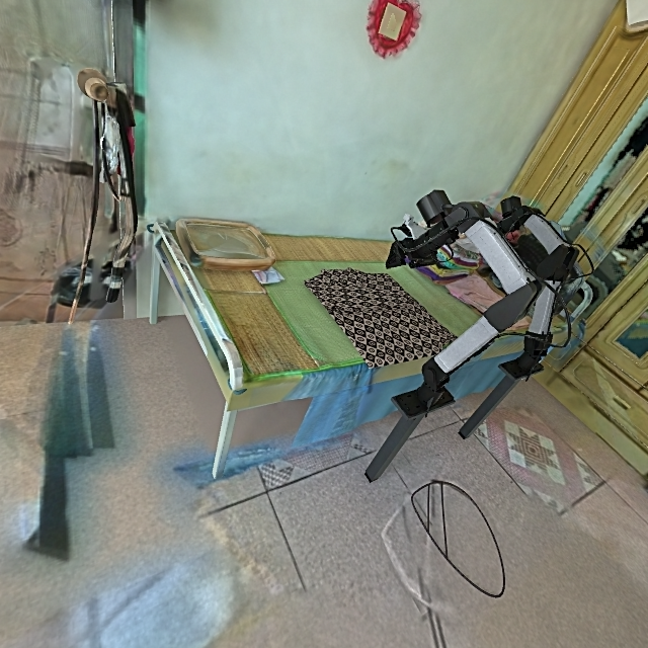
Measured from the camera, the farther of the brown framed panel at <222, 242> and the yellow wardrobe drawer at <610, 390> is the yellow wardrobe drawer.
The surface at <614, 153> lies at roughly 1.8 m from the camera.
The vector from the brown framed panel at <222, 242> to the yellow wardrobe drawer at <610, 390> has a length of 2.0 m.
Seen from the camera, the surface at <556, 124> lies at a depth of 2.0 m.
